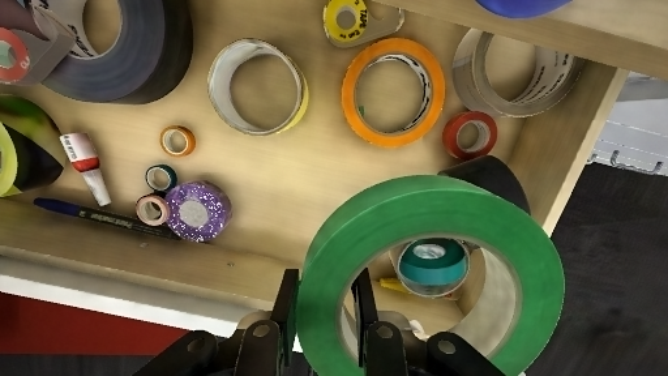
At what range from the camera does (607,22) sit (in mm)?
139

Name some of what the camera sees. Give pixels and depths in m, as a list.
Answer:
- clear tape (559, 82): 0.248 m
- large green tape (535, 300): 0.114 m
- small red tape (457, 152): 0.290 m
- white glue tube (82, 144): 0.292 m
- orange masking tape (364, 60): 0.263 m

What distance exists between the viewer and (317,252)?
10.7 cm

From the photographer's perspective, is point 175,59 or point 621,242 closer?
point 175,59

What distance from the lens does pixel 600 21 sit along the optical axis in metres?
0.14

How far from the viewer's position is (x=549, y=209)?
0.24 m

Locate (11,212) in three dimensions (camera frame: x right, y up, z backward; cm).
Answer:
(-37.5, -2.8, -30.7)

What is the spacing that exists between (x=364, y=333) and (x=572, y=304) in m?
1.60

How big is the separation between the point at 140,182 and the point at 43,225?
0.11 m

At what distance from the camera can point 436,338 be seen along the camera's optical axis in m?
0.09

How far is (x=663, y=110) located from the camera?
243mm

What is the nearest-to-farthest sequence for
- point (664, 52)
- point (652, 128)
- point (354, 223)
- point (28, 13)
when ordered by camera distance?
point (354, 223) < point (664, 52) < point (28, 13) < point (652, 128)

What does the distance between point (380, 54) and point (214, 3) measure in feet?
0.59

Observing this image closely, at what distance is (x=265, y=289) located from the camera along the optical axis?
285 millimetres

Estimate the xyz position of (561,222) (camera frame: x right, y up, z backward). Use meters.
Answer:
(0.948, -0.144, -1.100)

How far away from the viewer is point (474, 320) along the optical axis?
0.456ft

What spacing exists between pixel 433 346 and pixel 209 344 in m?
0.07

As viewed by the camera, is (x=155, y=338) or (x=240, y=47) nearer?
(x=240, y=47)
